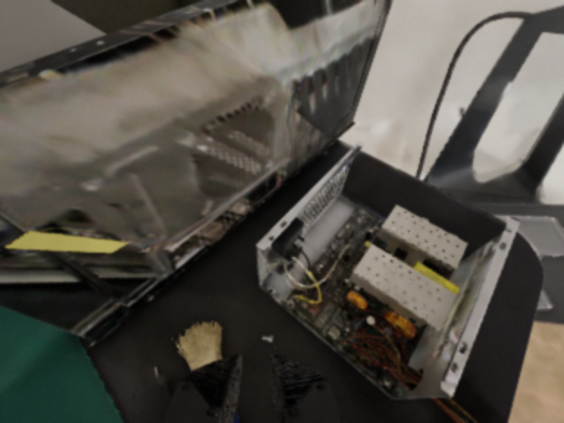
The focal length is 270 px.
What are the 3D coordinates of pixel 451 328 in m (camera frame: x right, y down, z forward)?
(0.121, 0.084, 0.208)

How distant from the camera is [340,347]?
0.235 m

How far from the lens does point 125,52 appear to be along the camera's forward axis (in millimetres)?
118

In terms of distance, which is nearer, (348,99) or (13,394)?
(13,394)

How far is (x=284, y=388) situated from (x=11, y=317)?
0.868 feet

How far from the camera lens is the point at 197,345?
22.3 cm

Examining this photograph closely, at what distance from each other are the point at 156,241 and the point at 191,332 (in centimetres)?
8.5

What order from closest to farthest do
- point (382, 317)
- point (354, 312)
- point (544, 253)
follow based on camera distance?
point (382, 317)
point (354, 312)
point (544, 253)

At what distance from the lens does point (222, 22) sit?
0.150 meters

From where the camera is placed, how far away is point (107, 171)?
5.68 inches

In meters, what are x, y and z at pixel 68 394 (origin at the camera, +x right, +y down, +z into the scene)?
(-0.169, 0.143, 0.202)

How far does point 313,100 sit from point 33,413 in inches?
14.11

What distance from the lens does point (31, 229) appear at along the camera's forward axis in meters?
0.129

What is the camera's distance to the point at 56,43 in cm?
13.4

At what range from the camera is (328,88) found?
0.294 meters

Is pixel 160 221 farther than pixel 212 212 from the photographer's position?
No

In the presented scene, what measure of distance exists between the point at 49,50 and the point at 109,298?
0.167 metres
